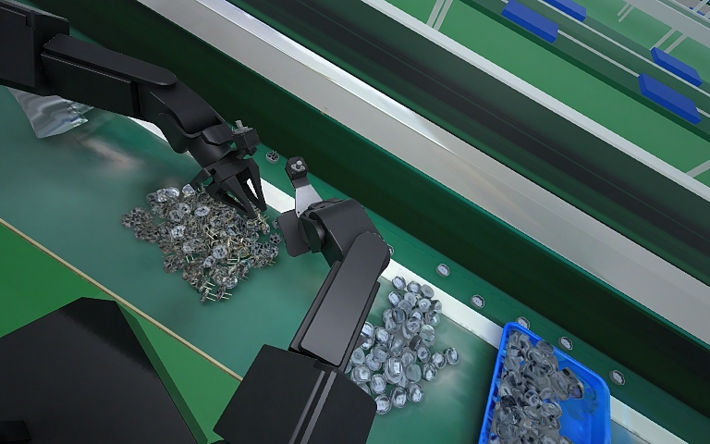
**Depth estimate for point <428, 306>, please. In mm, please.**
approximately 617 millimeters

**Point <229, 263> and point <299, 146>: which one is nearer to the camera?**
point <229, 263>

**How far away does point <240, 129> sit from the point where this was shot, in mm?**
approximately 428 millimeters

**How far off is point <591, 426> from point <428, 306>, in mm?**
approximately 389 millimeters

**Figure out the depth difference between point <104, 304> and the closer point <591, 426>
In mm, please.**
approximately 309 millimeters

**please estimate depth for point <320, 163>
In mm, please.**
approximately 779 millimeters

